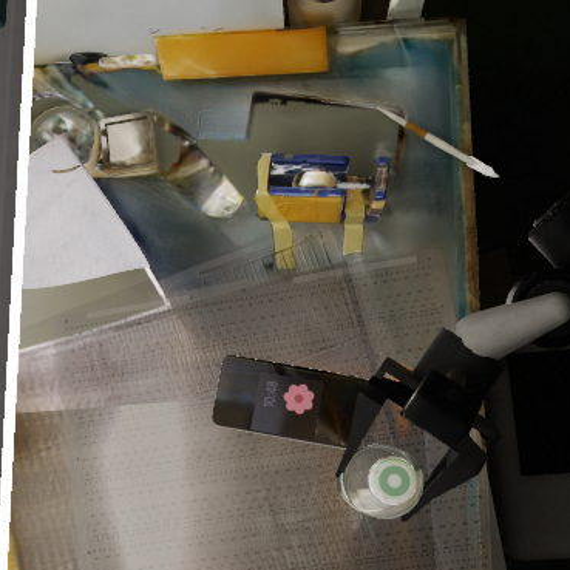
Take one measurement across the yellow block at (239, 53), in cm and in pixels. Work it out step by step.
Physical size ~ 25.8 cm
Edge pixels: (99, 62), (327, 49)
Size in pixels = sqrt((327 - 99)**2 + (62 - 49)**2) = 228 px
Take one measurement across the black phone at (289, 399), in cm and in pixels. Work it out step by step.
Physical size ~ 7.6 cm
Edge pixels: (283, 438), (295, 366)
Size in pixels = sqrt((295 - 283)**2 + (438 - 366)**2) = 73 px
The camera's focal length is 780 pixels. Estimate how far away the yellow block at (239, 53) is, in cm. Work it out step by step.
Distance from the camera = focal length * physical size / size in pixels = 780 * 25.8 / 228 = 88.3 cm
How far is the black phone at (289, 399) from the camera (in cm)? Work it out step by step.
Distance from the camera = focal length * physical size / size in pixels = 780 * 7.6 / 73 = 81.2 cm
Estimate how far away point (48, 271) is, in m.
0.871
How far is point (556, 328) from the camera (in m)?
0.560
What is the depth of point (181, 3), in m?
0.786
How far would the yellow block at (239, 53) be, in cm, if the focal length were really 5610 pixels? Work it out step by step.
Distance from the camera = focal length * physical size / size in pixels = 5610 * 25.8 / 228 = 634.8 cm
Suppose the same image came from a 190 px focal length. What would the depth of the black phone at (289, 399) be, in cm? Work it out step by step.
Distance from the camera = focal length * physical size / size in pixels = 190 * 7.6 / 73 = 19.8 cm
